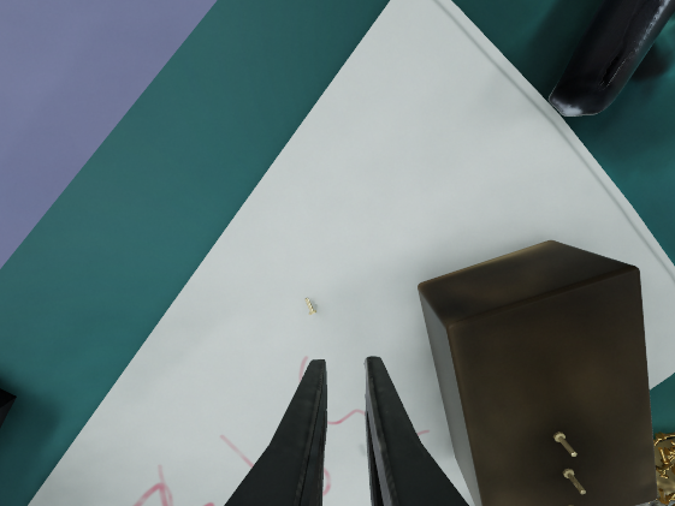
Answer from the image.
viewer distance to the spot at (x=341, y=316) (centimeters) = 16.2
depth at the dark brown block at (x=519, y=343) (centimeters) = 11.4
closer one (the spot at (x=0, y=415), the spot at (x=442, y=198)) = spot at (x=442, y=198)
